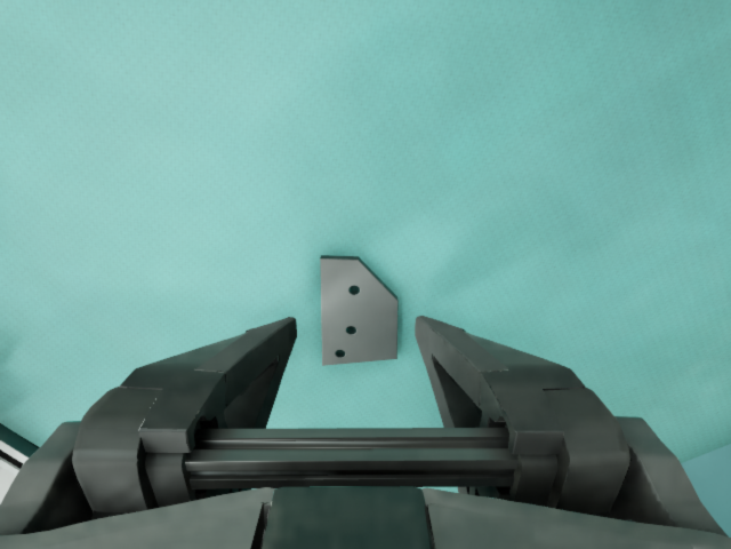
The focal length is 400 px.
To line the gripper up with the plate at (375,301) in its own frame, it must move 0.4cm up.
To line the gripper up with the surface at (695,439) in its own frame, it must move 9.3cm down.
To line the gripper up with the surface at (529,347) in its own frame, it must move 2.6cm down.
To line the gripper up with the surface at (56,368) in its own frame, it must move 3.7cm down.
In this image, the surface at (695,439) sits on the gripper's right.
The axial distance from the jaws to the plate is 1.6cm.
The surface at (56,368) lies ahead of the gripper tips, along the gripper axis, by 1.5cm.
The surface at (529,347) sits 20.7cm from the camera.
